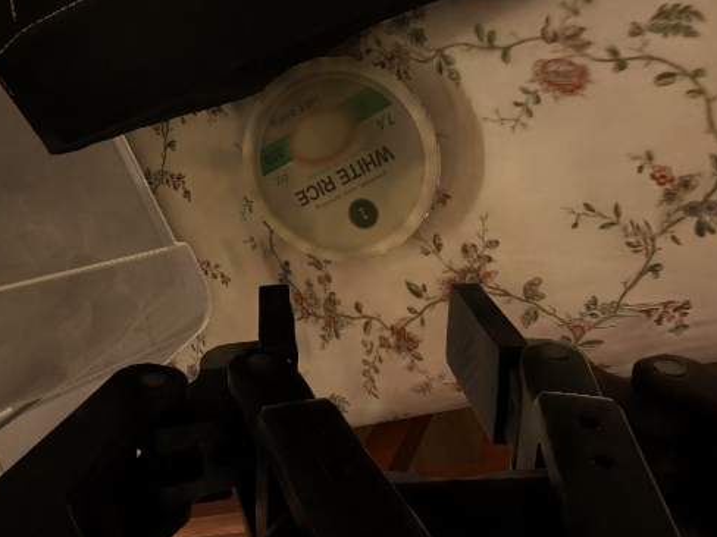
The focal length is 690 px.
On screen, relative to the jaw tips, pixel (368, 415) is lower.
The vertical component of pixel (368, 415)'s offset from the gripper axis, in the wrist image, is 19.9 cm down.
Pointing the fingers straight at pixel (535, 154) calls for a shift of 12.9 cm right and 0.4 cm up.
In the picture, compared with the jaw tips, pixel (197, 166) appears higher.
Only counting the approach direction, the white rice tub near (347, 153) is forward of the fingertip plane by 24.5 cm.
